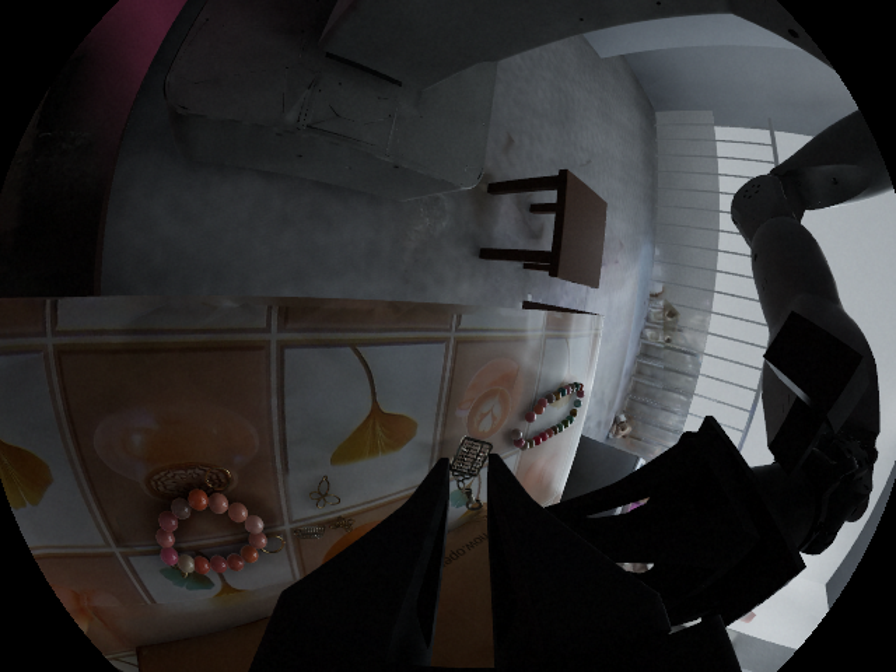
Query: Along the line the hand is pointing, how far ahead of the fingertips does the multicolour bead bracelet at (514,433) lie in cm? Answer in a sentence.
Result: In the gripper's forward direction, the gap from the tips to the multicolour bead bracelet at (514,433) measures 12.4cm.
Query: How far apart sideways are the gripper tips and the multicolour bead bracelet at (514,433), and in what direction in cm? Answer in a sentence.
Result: To be in line with the multicolour bead bracelet at (514,433), the fingertips should slide 3.9cm right.
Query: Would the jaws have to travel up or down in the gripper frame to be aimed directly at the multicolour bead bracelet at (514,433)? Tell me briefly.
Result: Shift down.
